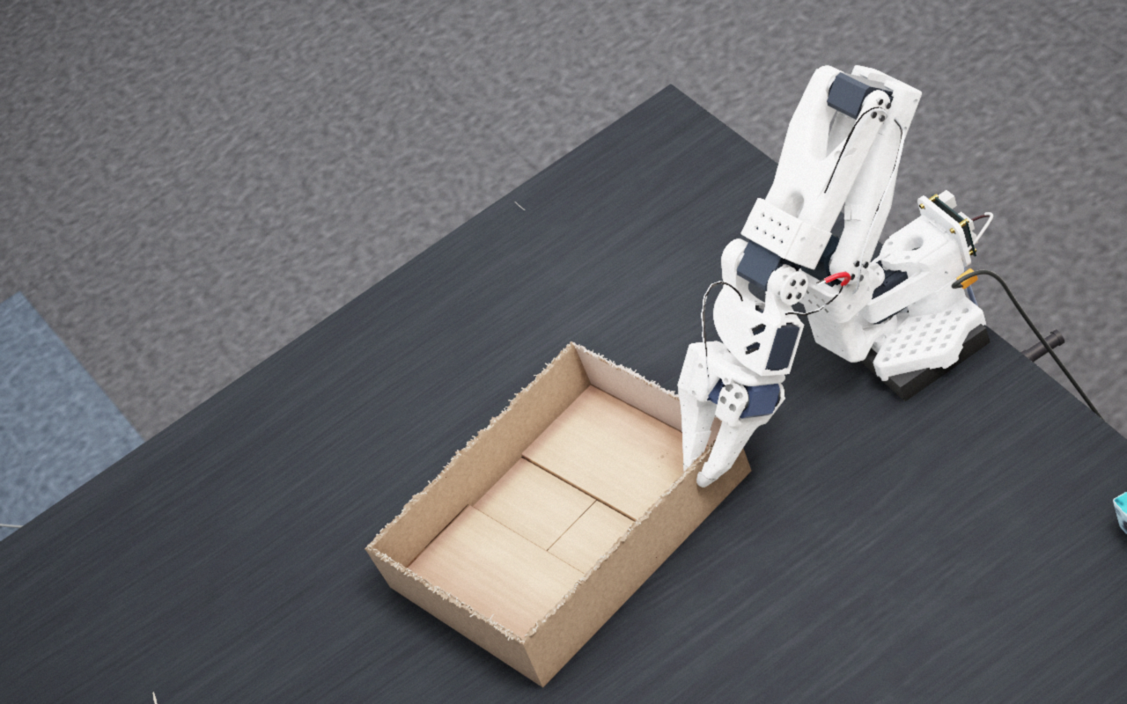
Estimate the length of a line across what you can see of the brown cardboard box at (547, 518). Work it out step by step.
Real size ≈ 23.8 cm
Edges: (446, 624), (670, 390)
Size in pixels = √((670 - 446)² + (624 - 390)²) = 324 px
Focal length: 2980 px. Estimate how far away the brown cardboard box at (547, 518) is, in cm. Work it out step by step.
Distance from the camera = focal length · real size / size in pixels = 2980 · 23.8 / 324 = 218.9 cm
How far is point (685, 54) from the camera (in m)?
3.195
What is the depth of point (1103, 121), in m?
2.938
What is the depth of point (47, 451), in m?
3.067
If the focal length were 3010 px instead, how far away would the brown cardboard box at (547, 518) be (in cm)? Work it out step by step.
Distance from the camera = focal length · real size / size in pixels = 3010 · 23.8 / 324 = 221.1 cm
